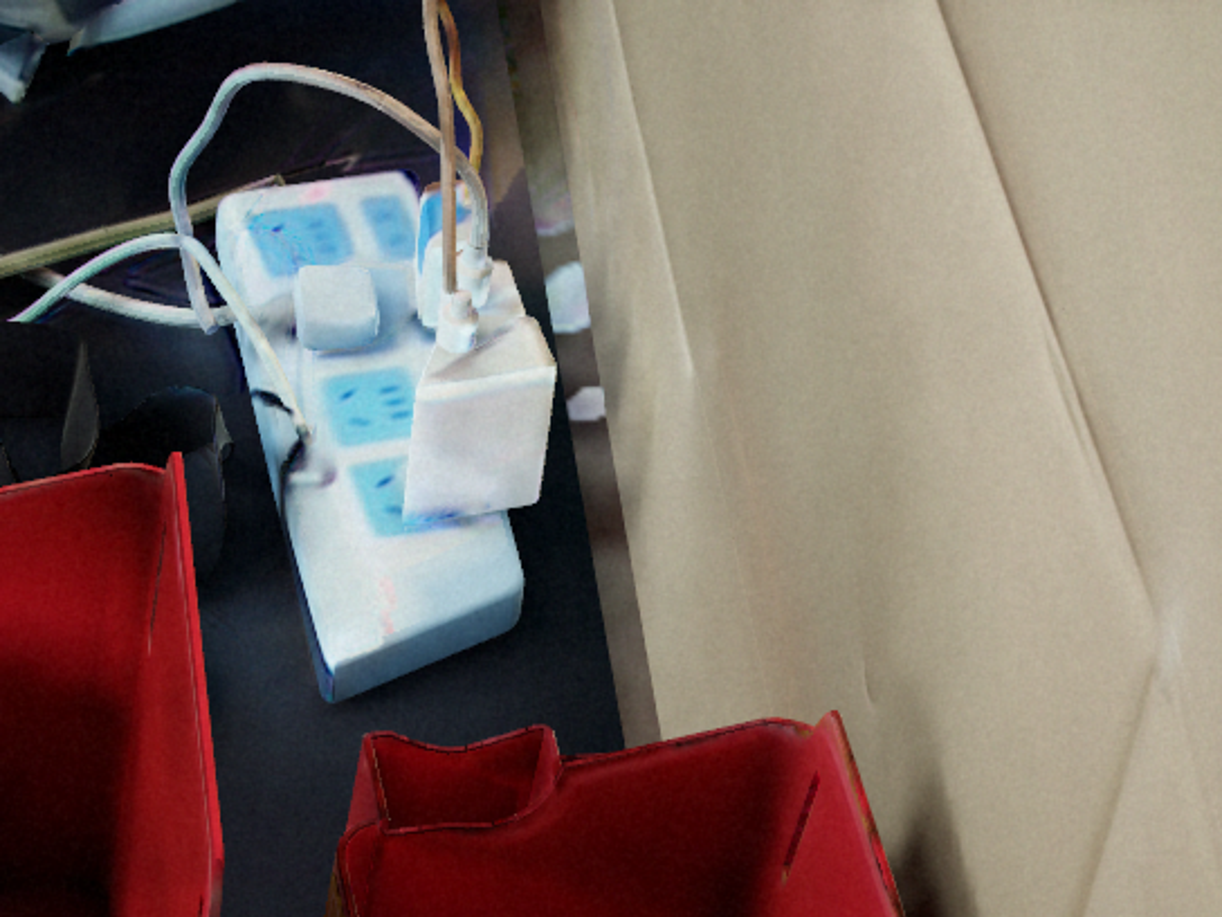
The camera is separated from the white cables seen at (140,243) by 1.5 m.
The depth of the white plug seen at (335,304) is 1.5 m.
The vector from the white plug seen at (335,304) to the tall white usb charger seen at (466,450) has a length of 0.1 m.
